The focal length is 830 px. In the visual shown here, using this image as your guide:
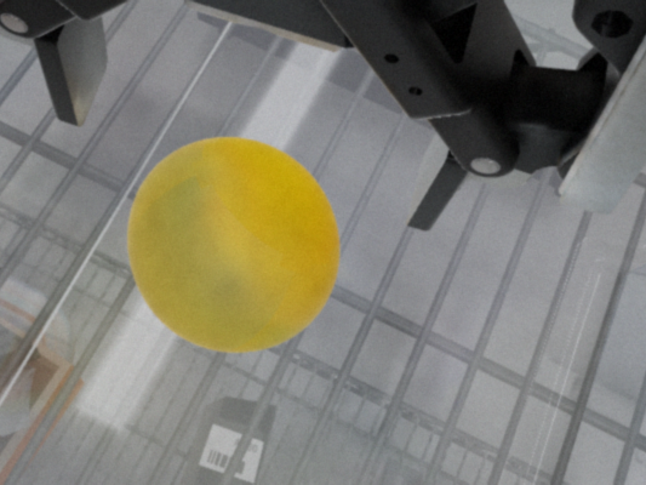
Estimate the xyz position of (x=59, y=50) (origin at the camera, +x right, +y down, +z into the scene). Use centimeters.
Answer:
(-5.7, -4.1, 17.8)

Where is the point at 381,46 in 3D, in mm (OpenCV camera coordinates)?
(10, -32, 137)

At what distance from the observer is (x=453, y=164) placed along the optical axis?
0.177m

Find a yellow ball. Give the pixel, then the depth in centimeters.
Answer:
(244, 257), 22.6 centimeters

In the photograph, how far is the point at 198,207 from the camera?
22.9 cm

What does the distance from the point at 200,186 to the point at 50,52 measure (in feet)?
0.211

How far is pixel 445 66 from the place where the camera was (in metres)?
0.142

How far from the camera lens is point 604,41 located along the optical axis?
0.420 feet

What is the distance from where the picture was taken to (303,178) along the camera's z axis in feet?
0.810

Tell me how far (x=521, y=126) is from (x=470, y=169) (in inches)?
0.53

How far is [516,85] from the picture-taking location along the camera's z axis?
0.169 metres

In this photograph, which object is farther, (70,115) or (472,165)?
(70,115)

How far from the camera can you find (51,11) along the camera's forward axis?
0.522 ft

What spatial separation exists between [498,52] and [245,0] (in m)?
0.050

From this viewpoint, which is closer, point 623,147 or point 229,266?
point 623,147

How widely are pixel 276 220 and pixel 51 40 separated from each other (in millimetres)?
81

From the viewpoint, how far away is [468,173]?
0.592ft
